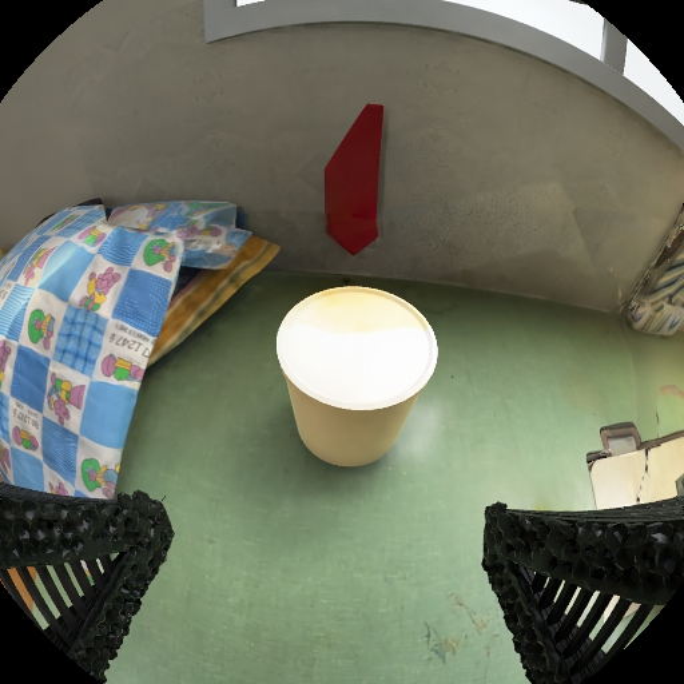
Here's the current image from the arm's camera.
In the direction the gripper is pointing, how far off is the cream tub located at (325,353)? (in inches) Close to 3.0 in.
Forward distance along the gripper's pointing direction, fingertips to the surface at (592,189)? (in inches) Approximately 5.0 in.
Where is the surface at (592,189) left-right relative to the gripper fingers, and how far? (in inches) About 11.4 in to the right.
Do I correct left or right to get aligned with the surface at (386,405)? Right, as far as I can tell.
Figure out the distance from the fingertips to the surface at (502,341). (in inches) 11.3 in.
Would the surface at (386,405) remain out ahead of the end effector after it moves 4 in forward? no
